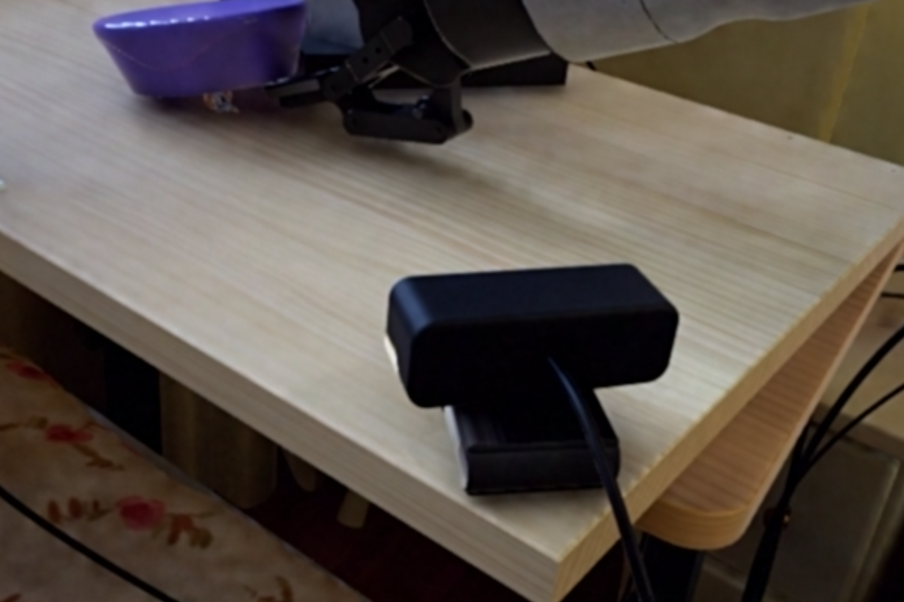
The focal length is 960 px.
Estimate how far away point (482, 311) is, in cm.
25.3
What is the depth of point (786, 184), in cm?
51.7
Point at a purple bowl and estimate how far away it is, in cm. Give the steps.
Position in the image: (155, 58)
Edges: (110, 58), (302, 36)
Span in pixels = √((302 − 110)² + (58 − 36)²) = 193 px
True span ≈ 9.1 cm
Distance = focal length × true span ÷ span in pixels = 960 × 9.1 ÷ 193 = 45.3 cm
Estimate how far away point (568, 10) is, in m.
0.369
